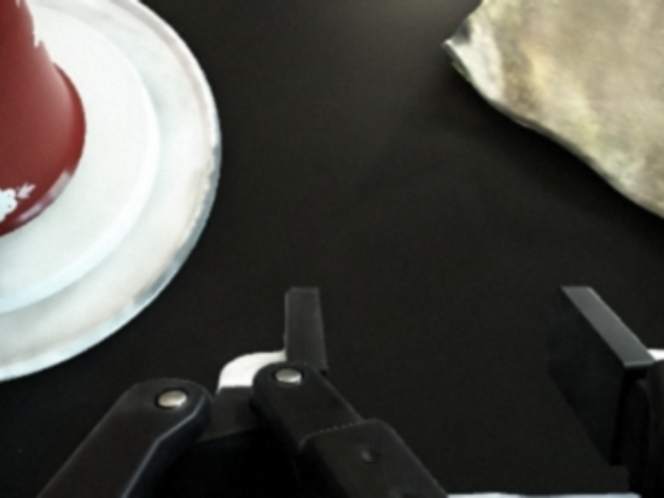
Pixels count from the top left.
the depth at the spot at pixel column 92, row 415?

Depth: 26.7 centimeters.

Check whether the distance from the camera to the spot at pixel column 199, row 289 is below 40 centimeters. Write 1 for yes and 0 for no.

1

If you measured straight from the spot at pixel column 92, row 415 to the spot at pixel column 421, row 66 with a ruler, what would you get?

It comes to 20.1 centimeters.

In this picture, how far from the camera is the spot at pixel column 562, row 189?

Somewhere near 31.4 centimeters.

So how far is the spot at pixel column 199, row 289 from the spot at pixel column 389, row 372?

Looks like 7.9 centimeters.

